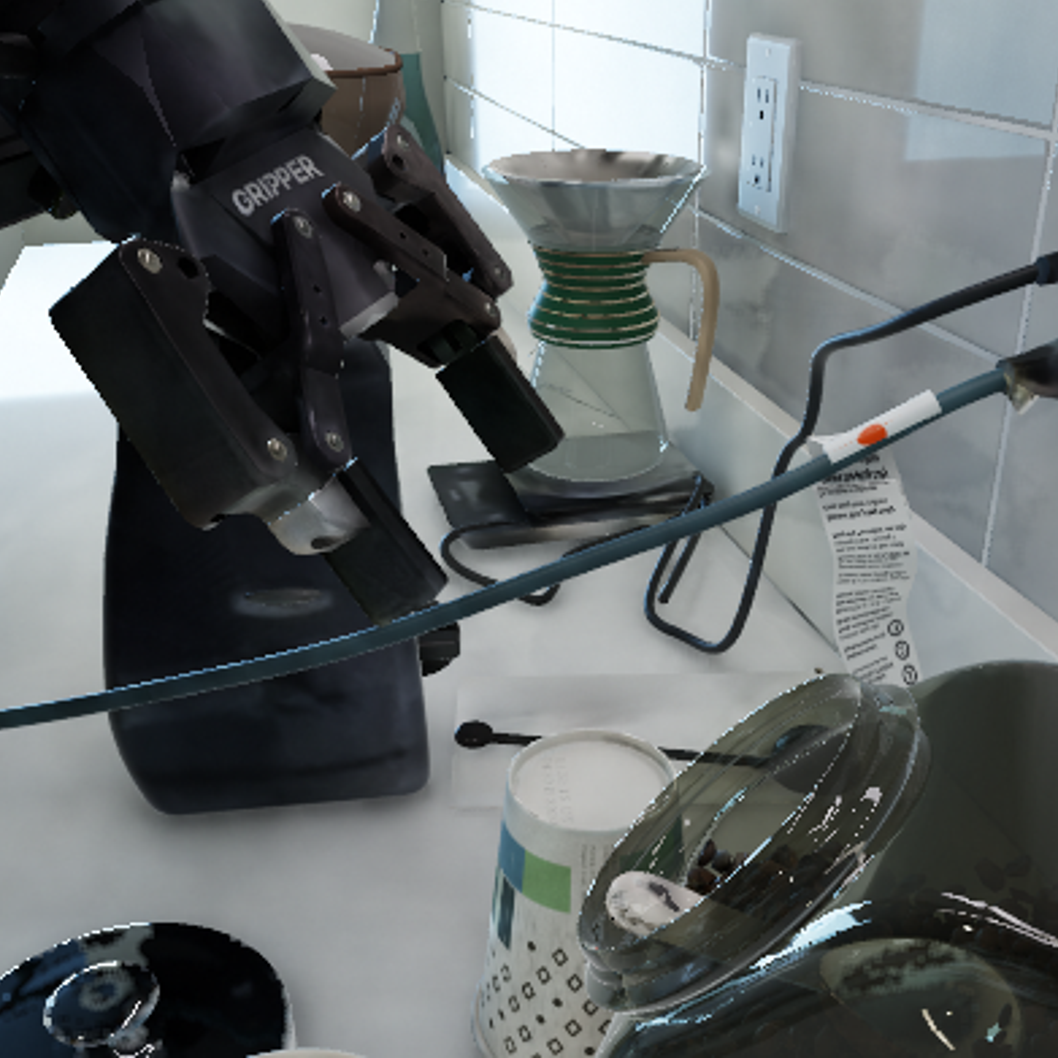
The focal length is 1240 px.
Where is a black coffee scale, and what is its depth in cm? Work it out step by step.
Pixel: (577, 510)
Edge pixels: (444, 508), (697, 483)
Apparent size = √((697 − 444)² + (508 − 483)²) = 254 px
True size ≈ 18.1 cm
Distance = focal length × true size ÷ apparent size = 1240 × 18.1 ÷ 254 = 88.4 cm
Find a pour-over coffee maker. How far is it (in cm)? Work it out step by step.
Pixel: (585, 285)
Edge pixels: (594, 149), (620, 478)
Apparent size = √((620 − 594)² + (478 − 149)²) = 330 px
True size ≈ 24.2 cm
Distance = focal length × true size ÷ apparent size = 1240 × 24.2 ÷ 330 = 90.9 cm
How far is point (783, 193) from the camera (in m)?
0.77
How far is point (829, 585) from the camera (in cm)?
73.6
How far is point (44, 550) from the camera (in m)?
0.86
